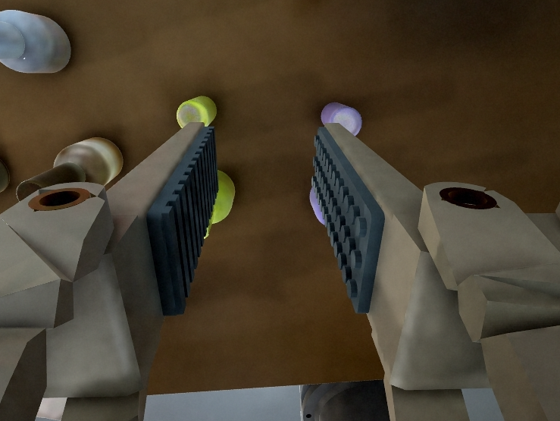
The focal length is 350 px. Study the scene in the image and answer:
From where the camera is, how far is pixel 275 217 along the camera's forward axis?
0.25m

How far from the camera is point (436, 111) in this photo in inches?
8.90

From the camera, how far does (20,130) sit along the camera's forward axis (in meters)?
0.22

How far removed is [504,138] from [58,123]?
28.9 cm

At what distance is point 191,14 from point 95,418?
0.687 ft

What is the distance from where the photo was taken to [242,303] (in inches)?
10.84

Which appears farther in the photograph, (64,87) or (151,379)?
(151,379)

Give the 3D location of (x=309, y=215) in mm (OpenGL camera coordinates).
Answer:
(21, -3, -249)

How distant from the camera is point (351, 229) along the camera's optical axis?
0.200 feet

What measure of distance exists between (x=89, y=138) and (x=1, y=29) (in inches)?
2.94

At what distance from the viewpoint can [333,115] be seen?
189 mm

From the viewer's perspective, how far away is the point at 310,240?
0.842 ft

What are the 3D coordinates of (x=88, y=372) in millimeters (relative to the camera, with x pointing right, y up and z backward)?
(-24, -20, -44)

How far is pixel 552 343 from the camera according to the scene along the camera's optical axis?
0.070ft

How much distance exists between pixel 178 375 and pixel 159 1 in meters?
0.28

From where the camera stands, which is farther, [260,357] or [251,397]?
[251,397]

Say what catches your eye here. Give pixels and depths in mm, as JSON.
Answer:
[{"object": "pale grey-blue nail polish", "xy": [54, 48], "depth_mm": 185}]
